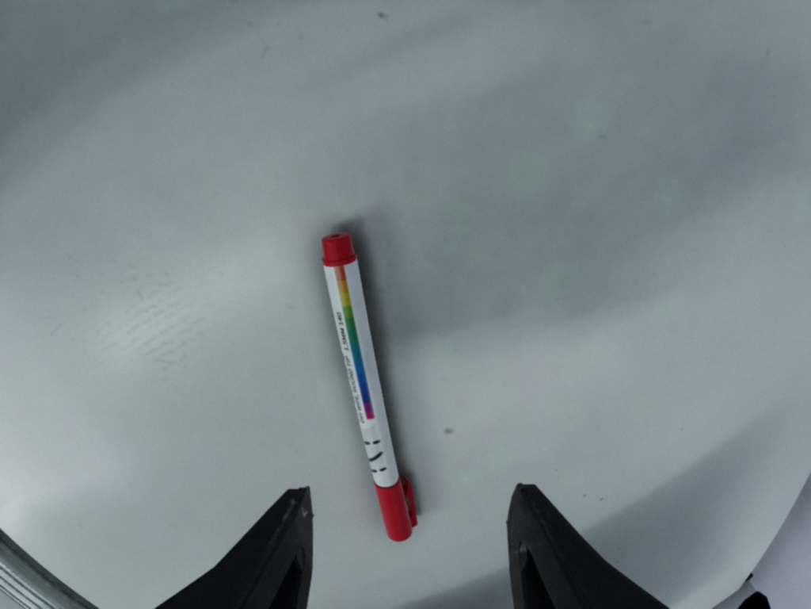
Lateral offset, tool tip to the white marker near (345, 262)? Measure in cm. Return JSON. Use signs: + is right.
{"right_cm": -1.8}
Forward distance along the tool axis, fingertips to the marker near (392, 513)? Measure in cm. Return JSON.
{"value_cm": 4.6}
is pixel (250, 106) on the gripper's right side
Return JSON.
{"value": false}
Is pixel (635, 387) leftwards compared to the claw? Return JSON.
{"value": false}
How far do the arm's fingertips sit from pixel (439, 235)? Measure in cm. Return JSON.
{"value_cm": 8.1}
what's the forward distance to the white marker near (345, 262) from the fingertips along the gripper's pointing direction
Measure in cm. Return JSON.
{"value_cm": 4.7}
